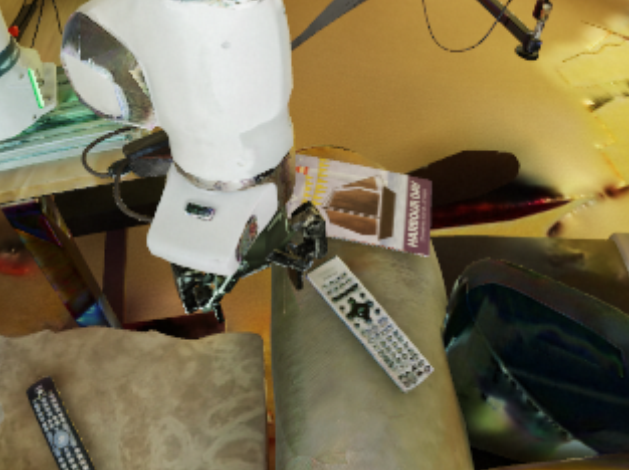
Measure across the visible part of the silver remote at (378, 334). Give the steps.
Actual span ≈ 19.0 cm
Edge pixels: (319, 263), (419, 383)
Apparent span = √((419 − 319)² + (383 − 263)²) = 156 px
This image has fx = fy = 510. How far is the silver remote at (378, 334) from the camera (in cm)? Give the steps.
Depth = focal length × actual span / apparent span = 510 × 19.0 / 156 = 62.1 cm
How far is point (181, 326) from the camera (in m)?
1.283
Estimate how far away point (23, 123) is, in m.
0.743
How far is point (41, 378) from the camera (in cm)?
71.5
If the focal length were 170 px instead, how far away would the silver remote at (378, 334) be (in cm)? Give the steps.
Depth = focal length × actual span / apparent span = 170 × 19.0 / 156 = 20.7 cm
